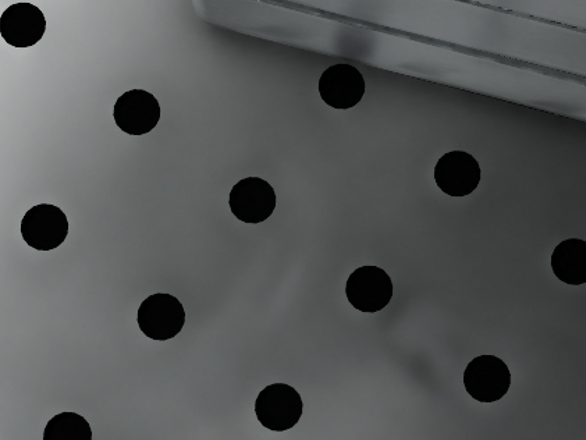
Looking through the camera, the point at <89, 203> is about 528 mm away.
The z-distance from the camera to the point at <159, 35> is 534 mm.
Along the camera's viewing axis, the point at <263, 249> is 527 mm out.
